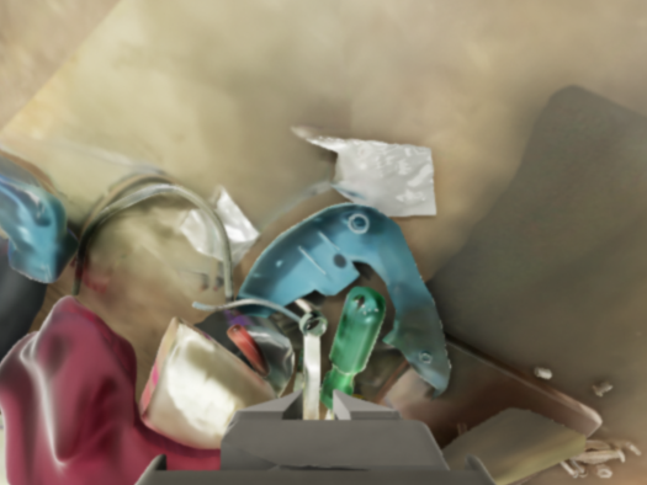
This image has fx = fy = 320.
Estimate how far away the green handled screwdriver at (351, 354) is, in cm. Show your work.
Real size ≈ 2.5 cm
Opposite edges: (331, 348), (368, 359)
Apparent size = √((368 − 331)² + (359 − 348)²) = 39 px
Distance = focal length × real size ÷ apparent size = 320 × 2.5 ÷ 39 = 20.5 cm
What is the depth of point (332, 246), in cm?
21.1
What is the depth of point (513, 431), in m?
0.21
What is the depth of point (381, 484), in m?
0.09
